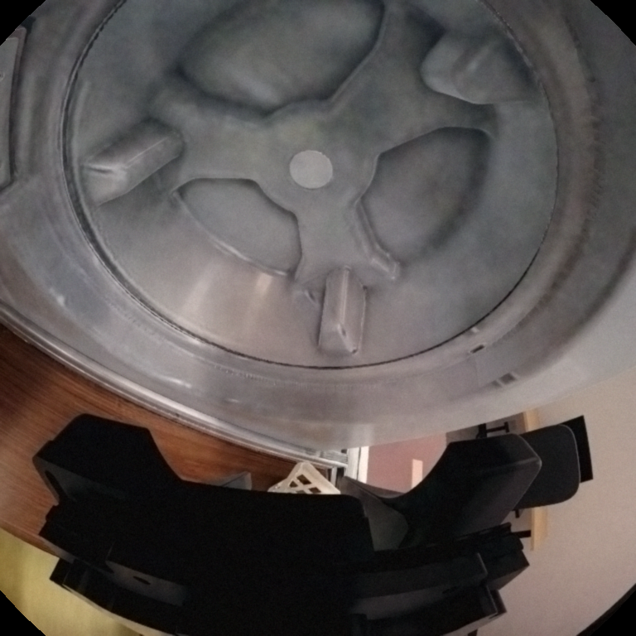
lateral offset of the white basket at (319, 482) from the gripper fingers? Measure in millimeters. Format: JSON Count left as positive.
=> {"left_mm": -16}
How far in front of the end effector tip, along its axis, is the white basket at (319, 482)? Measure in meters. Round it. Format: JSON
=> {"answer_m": 0.09}
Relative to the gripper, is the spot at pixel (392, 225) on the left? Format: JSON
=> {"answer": false}
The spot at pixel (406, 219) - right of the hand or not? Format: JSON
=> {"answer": true}
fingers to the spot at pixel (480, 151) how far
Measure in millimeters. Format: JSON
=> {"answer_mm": 225}
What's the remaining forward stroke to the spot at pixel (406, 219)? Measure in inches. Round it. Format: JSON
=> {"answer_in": 4}
